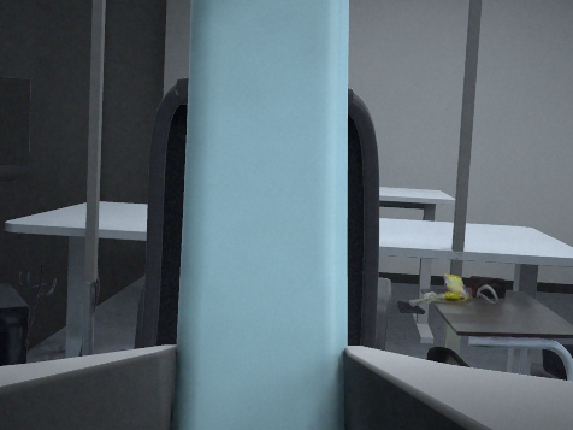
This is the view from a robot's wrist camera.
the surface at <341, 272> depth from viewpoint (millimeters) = 95
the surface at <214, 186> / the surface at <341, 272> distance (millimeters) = 19
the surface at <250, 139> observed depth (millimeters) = 101
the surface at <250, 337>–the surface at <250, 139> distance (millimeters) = 26
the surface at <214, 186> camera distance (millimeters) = 98
